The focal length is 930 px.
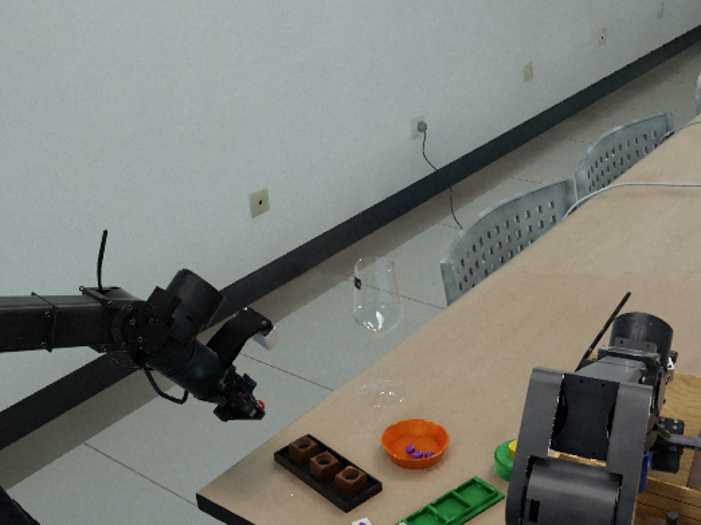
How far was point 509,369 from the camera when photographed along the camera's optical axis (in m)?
1.482

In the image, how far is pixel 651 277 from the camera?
5.685 ft

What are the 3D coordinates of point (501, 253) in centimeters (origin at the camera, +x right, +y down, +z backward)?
(31.6, -1.9, -195.3)

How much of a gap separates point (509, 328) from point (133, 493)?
4.183ft

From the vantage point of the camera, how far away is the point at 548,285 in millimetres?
1731

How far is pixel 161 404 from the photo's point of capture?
2786 mm

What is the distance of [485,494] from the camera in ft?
3.975

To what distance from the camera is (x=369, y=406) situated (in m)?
1.416

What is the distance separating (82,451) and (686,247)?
5.583 ft

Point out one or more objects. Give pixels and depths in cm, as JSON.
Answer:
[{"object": "orange bowl", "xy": [429, 434], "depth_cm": 132.9}, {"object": "stemmed glass", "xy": [378, 290], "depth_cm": 132.8}, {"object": "tray", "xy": [437, 521], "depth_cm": 117.1}, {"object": "black rectangular container", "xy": [335, 496], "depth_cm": 121.1}]

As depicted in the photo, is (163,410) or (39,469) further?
(163,410)

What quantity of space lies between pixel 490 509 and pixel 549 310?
0.537 metres

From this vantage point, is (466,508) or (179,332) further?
(466,508)

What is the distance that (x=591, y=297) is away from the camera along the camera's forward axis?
167.9cm

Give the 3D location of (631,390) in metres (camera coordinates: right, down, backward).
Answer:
(0.195, 0.089, -0.648)

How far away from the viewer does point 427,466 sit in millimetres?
1270

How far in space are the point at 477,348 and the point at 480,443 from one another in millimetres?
259

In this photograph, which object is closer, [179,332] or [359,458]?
[179,332]
